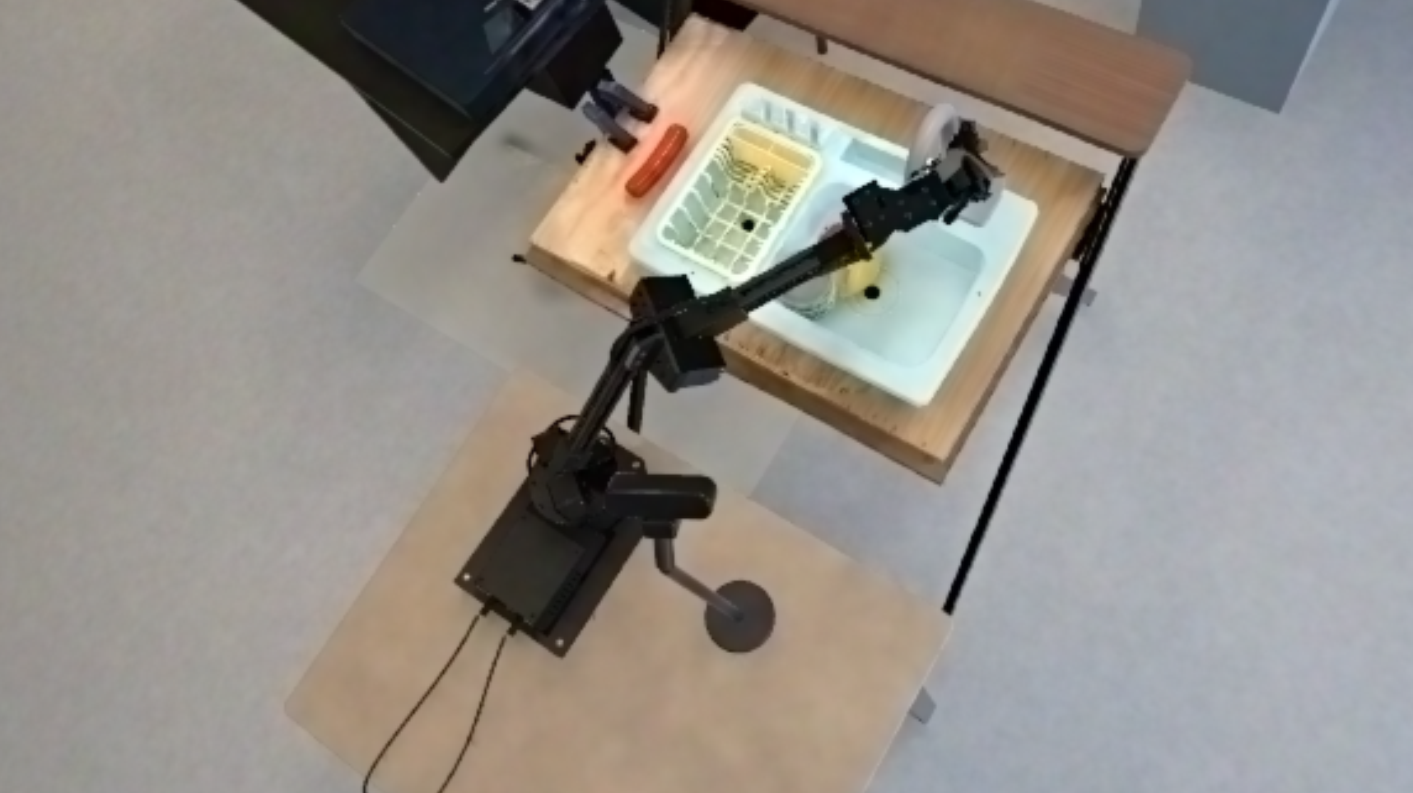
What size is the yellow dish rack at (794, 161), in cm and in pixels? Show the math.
Physical size: about 18.3 cm
Opposite edges: (695, 264), (780, 136)
Size in pixels = sqrt((780 - 695)^2 + (264 - 136)^2) = 154 px
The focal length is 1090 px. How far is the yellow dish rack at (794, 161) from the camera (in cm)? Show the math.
Depth = focal length * physical size / size in pixels = 1090 * 18.3 / 154 = 129.5 cm
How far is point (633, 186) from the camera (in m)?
1.35
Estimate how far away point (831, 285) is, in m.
1.20
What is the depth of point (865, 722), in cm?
110.8
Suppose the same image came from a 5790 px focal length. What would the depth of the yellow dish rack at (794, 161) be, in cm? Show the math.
Depth = focal length * physical size / size in pixels = 5790 * 18.3 / 154 = 688.0 cm
